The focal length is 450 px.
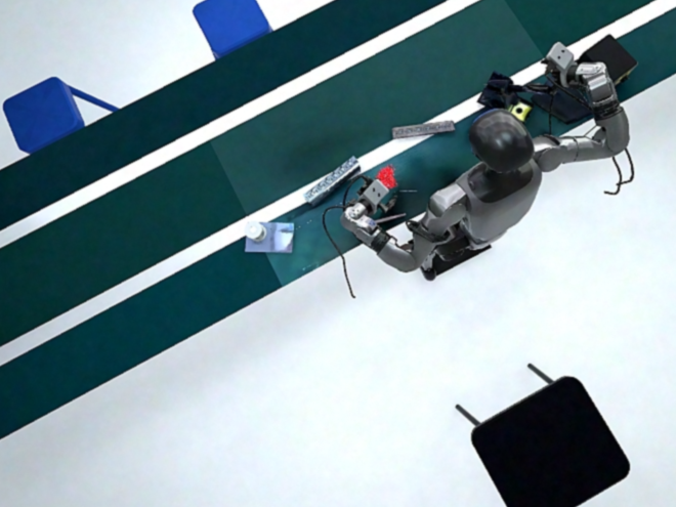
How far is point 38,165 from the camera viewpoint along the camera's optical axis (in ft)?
5.193

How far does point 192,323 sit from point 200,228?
299 millimetres

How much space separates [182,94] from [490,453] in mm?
1639

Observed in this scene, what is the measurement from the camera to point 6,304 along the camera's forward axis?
4.998 feet

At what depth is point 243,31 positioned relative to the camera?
6.293 feet

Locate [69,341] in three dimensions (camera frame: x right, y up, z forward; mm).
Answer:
(-833, -271, 1481)

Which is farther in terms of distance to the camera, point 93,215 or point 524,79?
point 93,215

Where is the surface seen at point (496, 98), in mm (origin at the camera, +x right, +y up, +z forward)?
(500, 488, 1365)

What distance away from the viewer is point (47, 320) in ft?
4.923

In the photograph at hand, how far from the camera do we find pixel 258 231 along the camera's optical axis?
1402mm

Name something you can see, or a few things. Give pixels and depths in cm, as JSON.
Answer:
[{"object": "soldering iron stand", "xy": [496, 82], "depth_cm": 134.5}, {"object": "lavender rectangular sheet", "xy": [273, 238], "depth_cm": 145.1}]

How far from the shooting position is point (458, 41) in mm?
1480

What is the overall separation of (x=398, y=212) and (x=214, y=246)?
60.0 centimetres

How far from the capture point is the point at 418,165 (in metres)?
1.434

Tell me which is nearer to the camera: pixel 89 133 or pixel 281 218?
pixel 281 218

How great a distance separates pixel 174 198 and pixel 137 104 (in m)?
0.366

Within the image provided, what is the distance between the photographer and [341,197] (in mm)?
1448
